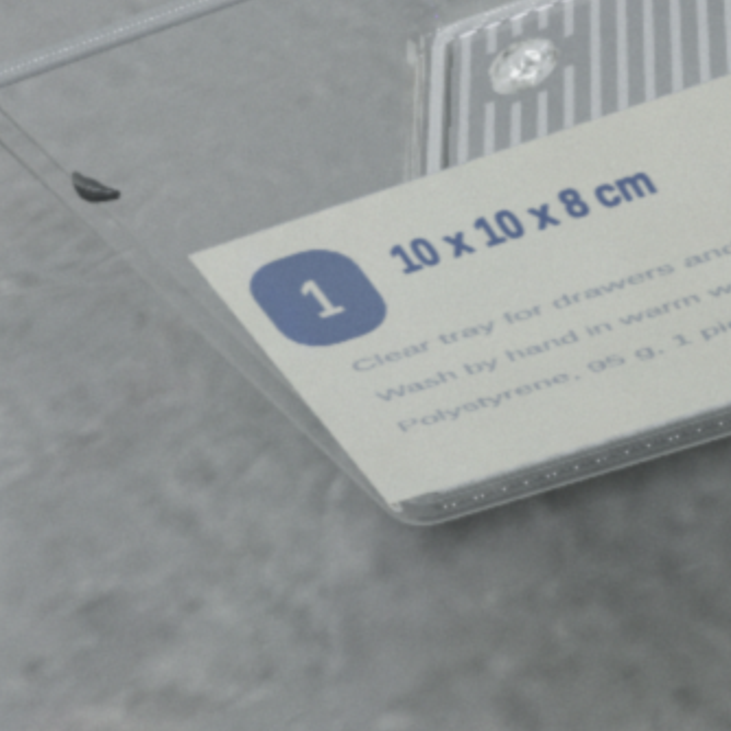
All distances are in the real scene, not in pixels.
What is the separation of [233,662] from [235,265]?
2.13 inches

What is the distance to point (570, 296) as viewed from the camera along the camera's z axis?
320mm

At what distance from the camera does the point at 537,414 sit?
334 mm

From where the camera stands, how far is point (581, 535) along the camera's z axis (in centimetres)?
34.4

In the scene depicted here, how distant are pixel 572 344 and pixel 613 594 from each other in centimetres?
2.6

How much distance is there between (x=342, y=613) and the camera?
0.35m

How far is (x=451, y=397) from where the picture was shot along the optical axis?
13.04 inches

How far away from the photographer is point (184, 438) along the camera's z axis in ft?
1.25

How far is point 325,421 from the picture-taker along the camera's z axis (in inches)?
13.14

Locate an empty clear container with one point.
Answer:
(640, 119)

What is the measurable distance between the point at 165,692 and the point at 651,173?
8.2 cm

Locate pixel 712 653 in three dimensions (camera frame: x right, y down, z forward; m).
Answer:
(0.032, 0.027, 0.326)

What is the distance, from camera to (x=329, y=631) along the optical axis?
0.35m

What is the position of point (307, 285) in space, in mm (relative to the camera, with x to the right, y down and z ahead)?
(-5, -7, 318)

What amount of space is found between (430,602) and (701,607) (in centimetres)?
3.0
